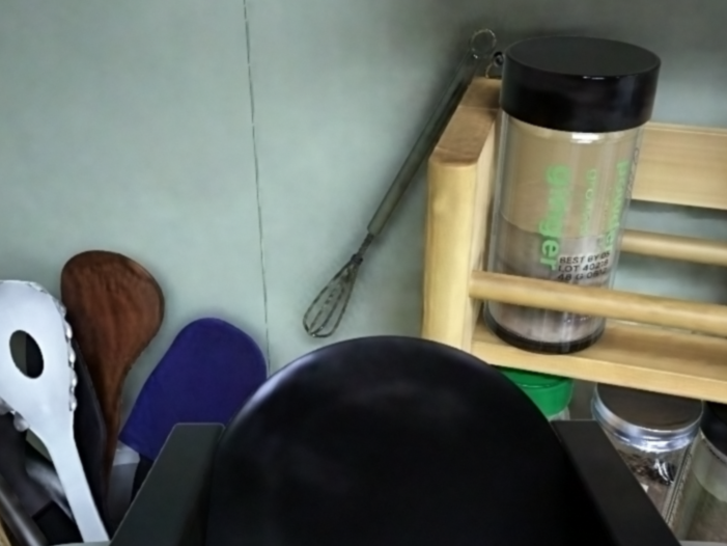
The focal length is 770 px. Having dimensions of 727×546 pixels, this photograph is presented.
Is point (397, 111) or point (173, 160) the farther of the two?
point (173, 160)

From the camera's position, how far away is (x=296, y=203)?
0.376 m

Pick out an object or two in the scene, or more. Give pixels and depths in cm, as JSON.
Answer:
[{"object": "kitchen utensil", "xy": [16, 306], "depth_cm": 42.1}, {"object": "hanging whisk", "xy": [418, 152], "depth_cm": 32.3}]

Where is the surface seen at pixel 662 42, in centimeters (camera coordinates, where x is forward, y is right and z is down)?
(29.5, 11.5, -8.9)

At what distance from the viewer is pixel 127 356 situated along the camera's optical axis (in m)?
0.439

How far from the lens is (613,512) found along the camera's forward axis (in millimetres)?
87

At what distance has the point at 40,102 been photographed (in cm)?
38.7

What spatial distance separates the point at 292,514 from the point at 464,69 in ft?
0.770

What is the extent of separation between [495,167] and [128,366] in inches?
9.89

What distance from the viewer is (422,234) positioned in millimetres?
365

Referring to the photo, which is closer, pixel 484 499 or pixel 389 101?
pixel 484 499

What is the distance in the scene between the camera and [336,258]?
38.5 cm

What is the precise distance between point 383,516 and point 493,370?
1.02 inches

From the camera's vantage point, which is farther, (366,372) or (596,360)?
(596,360)

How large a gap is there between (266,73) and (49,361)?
213mm

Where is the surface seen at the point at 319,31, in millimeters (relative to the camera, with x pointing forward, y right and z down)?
(330, -19, -104)

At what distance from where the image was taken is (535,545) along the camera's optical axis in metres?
0.095

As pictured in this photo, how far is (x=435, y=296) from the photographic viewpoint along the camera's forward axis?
260mm
